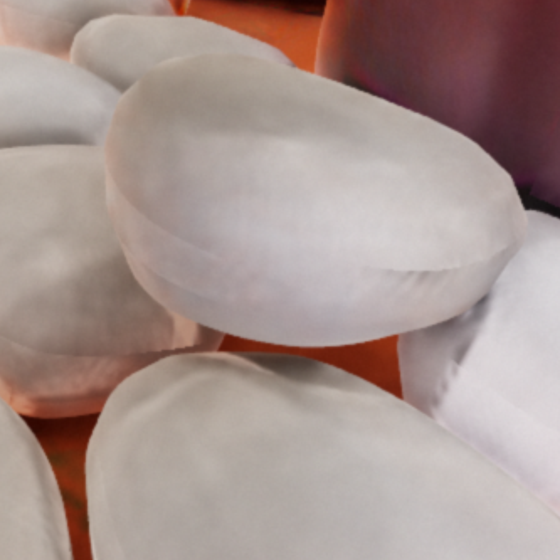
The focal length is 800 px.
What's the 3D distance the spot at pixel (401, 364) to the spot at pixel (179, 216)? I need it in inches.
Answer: approximately 2.6 in
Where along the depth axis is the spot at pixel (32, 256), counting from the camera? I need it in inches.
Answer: approximately 5.9 in
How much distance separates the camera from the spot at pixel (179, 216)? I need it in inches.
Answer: approximately 4.7 in
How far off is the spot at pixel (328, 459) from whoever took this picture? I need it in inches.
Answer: approximately 4.8 in
